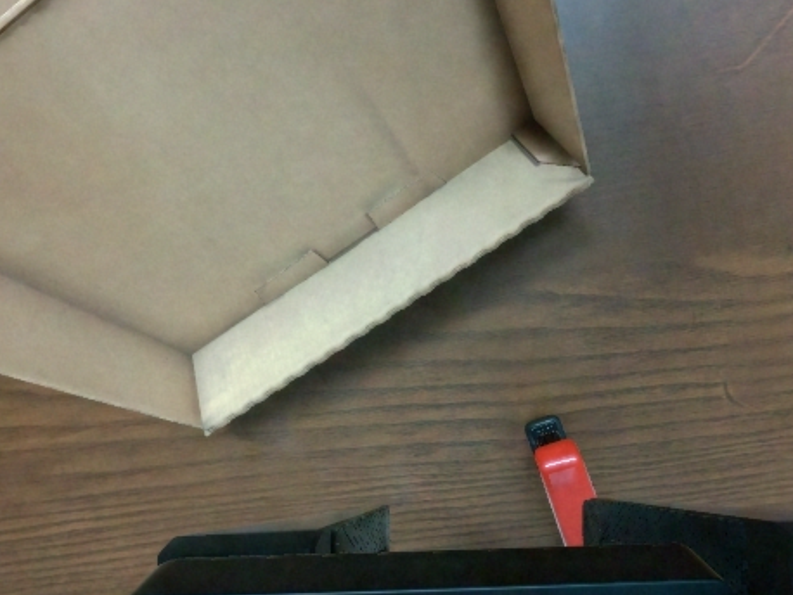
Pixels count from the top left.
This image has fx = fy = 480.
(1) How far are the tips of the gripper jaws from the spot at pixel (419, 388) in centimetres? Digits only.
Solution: 11.3
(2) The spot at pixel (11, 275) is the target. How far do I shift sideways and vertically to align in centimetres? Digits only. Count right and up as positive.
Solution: [-16.1, +7.1]
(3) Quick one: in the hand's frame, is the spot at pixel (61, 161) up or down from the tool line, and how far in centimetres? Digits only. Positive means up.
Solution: +10.6
